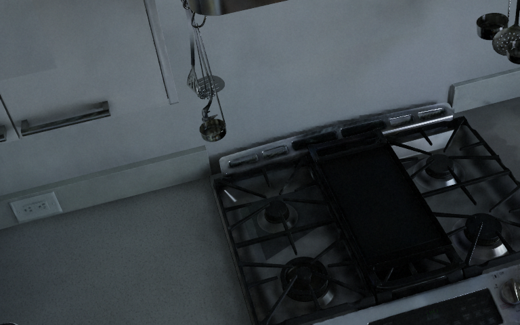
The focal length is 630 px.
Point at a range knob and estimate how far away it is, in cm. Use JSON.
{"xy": [509, 293], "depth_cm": 141.5}
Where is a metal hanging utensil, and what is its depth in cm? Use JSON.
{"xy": [204, 114], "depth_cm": 139.9}
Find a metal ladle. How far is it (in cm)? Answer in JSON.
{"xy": [491, 25], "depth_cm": 157.4}
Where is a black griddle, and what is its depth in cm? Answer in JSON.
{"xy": [372, 227], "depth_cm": 155.1}
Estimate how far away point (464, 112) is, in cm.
193.6
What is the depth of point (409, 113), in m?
1.851
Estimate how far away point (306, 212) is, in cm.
174.6
